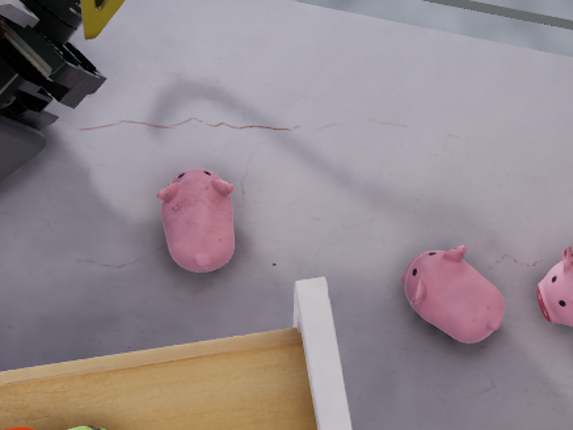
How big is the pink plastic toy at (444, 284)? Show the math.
True size ≈ 4.6 cm
Edges: (421, 253), (484, 338)
Size in the image = √((484 - 421)² + (338 - 253)²) = 106 px
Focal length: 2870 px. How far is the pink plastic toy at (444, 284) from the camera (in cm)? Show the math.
Distance = focal length × true size / size in the image = 2870 × 4.6 / 106 = 124.5 cm
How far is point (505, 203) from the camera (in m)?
1.286
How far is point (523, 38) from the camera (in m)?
1.318
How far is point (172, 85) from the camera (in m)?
1.300
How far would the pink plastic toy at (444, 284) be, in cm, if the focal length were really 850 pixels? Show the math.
Distance = focal length × true size / size in the image = 850 × 4.6 / 106 = 36.9 cm
